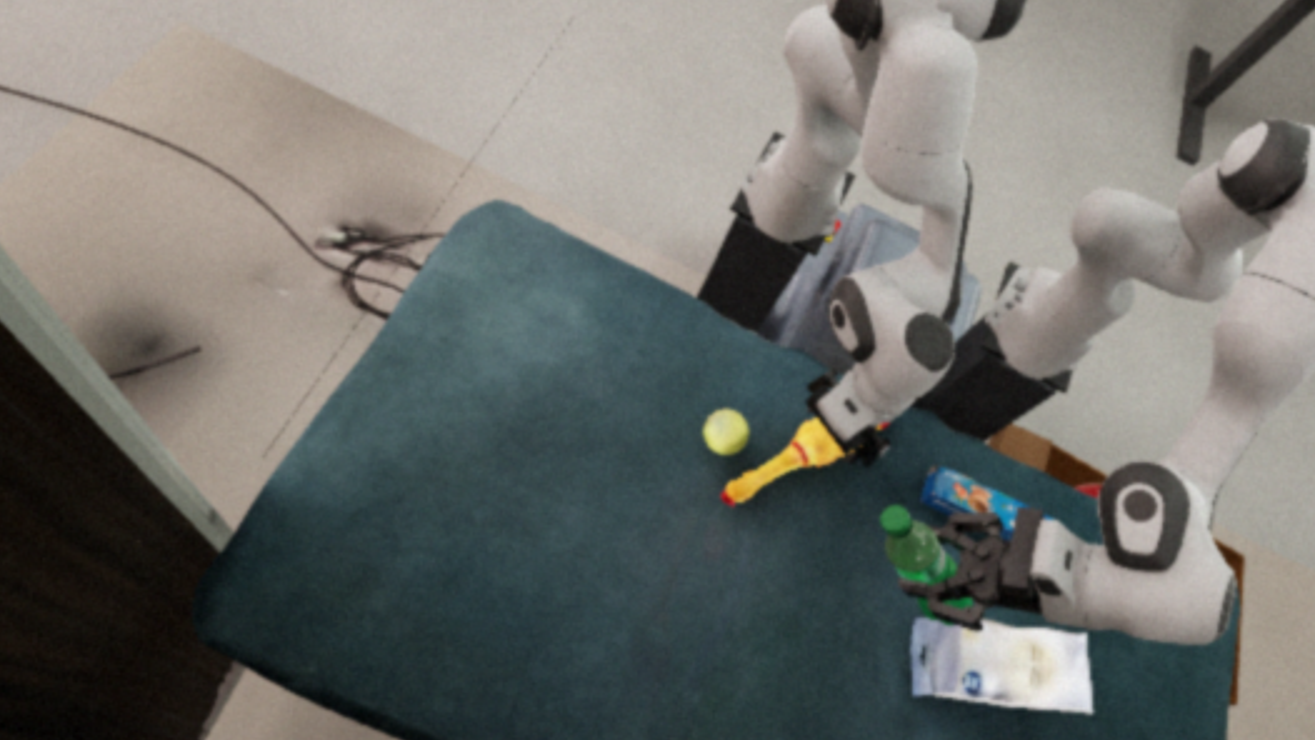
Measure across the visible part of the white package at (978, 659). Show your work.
Actual span ≈ 24.1 cm
Edges: (912, 651), (1089, 674)
Apparent span = sqrt((1089 - 912)^2 + (674 - 651)^2) = 178 px
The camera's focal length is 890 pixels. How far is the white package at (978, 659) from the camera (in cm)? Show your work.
Depth = focal length * actual span / apparent span = 890 * 24.1 / 178 = 120.5 cm
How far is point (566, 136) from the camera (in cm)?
241.3
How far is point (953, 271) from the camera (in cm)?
113.6
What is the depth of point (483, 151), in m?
2.317
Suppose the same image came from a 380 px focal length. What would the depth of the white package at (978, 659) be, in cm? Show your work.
Depth = focal length * actual span / apparent span = 380 * 24.1 / 178 = 51.4 cm
